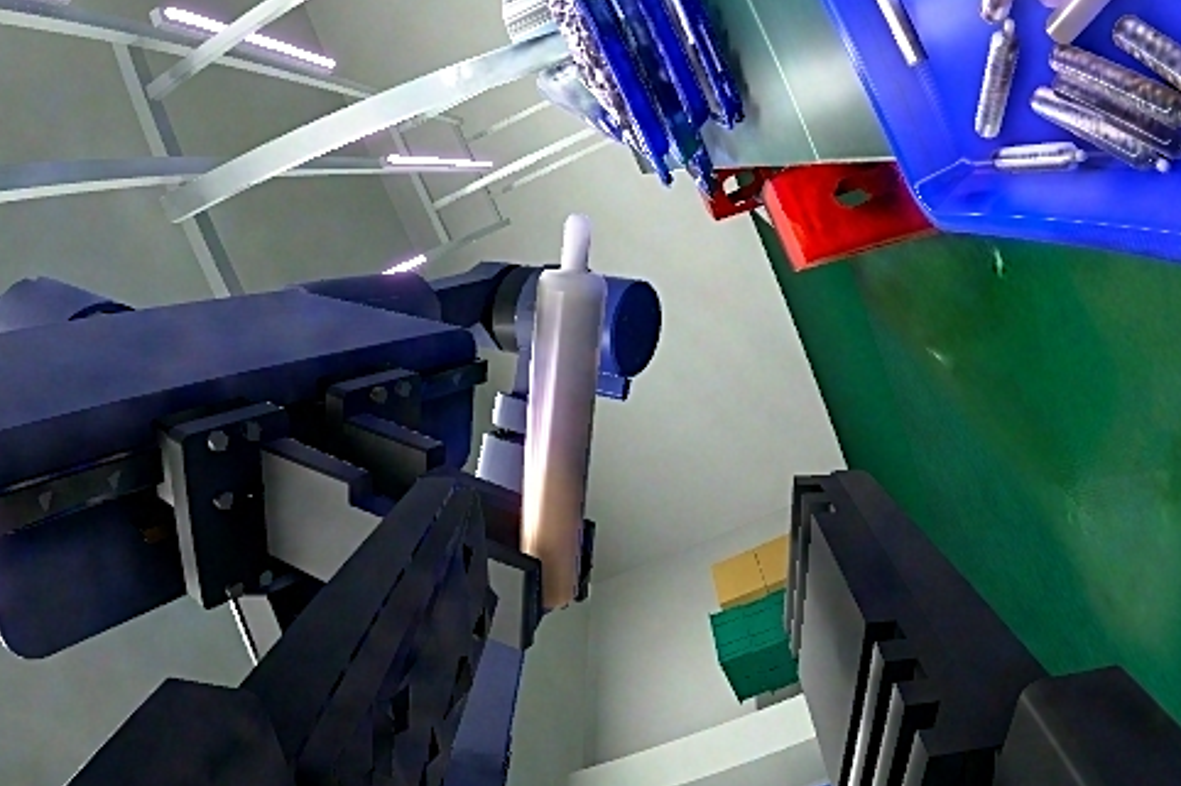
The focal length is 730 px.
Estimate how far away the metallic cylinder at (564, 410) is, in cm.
11.6
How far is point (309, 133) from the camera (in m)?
1.34
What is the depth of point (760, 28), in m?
0.56
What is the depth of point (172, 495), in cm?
11.8
